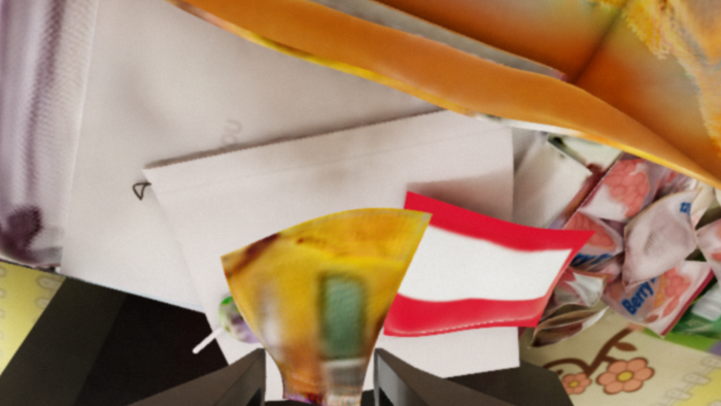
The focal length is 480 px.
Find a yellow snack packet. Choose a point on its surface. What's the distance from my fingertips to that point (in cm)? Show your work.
Where the fingertips would meet: pixel (319, 365), depth ≈ 17.0 cm
Yellow snack packet: pixel (334, 290), depth ≈ 14.7 cm
Ahead = object depth - fingertip depth = 14.7 - 17.0 = -2.3 cm
Right of the fingertips ≈ 0.4 cm
Down from the fingertips ≈ -3.1 cm
Distance = √(ahead² + right² + down²) = √((-2.3)² + 0.4² + (-3.1)²) = 3.9 cm
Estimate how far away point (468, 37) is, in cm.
21.1
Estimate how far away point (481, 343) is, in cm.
29.0
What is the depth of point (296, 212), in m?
0.239
